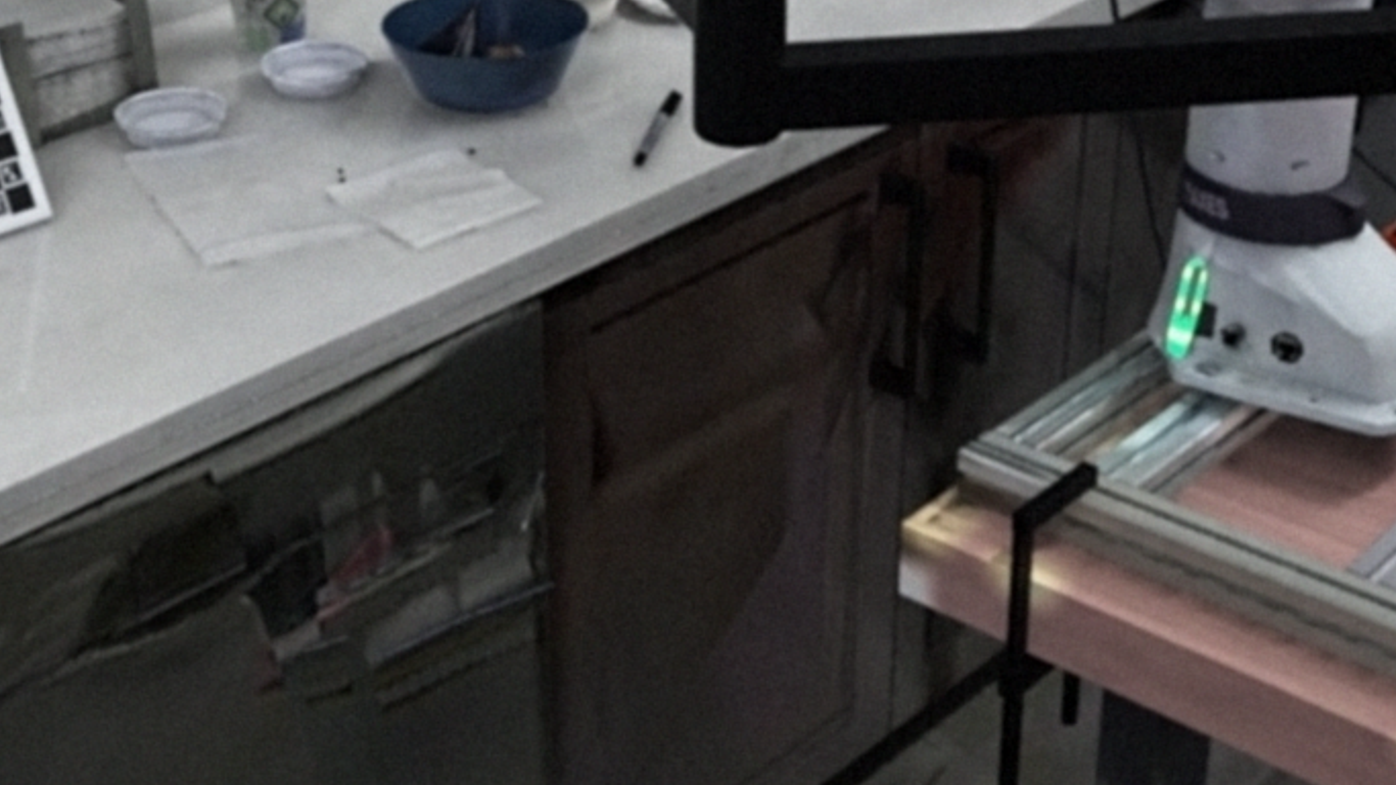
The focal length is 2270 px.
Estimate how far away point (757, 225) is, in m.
1.911
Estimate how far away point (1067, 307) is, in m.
2.356
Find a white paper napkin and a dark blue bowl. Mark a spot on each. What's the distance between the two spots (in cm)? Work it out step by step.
White paper napkin: at (266, 207), depth ≈ 174.5 cm
Dark blue bowl: at (528, 13), depth ≈ 199.8 cm
Difference in the image plane ≈ 25.6 cm
Depth difference = 199.8 - 174.5 = 25.3 cm
Total distance = √(difference in the image plane² + depth difference²) = √(25.6² + 25.3²) = 36.0 cm
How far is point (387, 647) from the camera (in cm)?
169.9
